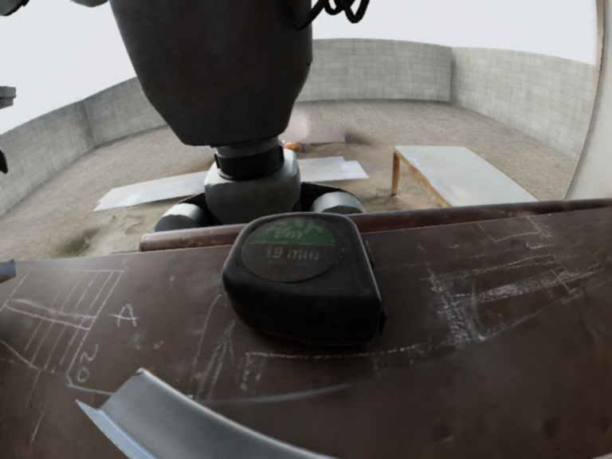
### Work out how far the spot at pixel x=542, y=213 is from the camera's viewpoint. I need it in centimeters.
21.0 cm.

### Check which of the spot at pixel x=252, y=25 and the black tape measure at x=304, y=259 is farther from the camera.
The spot at pixel x=252, y=25.

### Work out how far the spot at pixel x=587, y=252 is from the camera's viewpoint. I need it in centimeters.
14.6 cm.

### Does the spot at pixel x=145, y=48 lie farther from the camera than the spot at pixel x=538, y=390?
Yes.

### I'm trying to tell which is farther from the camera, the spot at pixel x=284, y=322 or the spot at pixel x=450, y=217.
The spot at pixel x=450, y=217.

